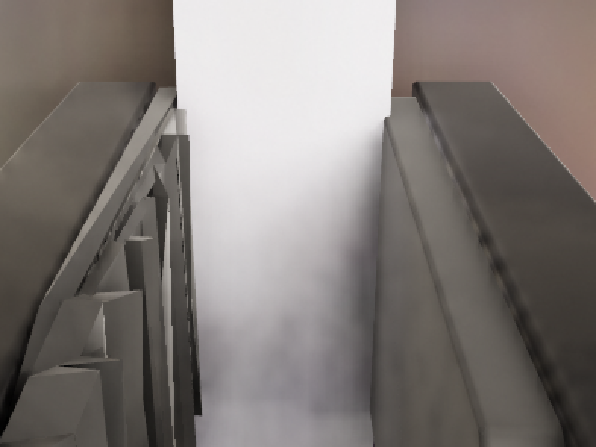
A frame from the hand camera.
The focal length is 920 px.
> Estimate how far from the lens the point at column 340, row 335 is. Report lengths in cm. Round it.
8
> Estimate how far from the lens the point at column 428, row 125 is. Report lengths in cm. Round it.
7
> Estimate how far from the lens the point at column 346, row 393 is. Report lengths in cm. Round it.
8
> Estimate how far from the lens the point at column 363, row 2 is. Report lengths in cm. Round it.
7
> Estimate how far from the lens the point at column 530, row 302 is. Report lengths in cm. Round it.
4
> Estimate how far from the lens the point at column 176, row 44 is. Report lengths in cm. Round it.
7
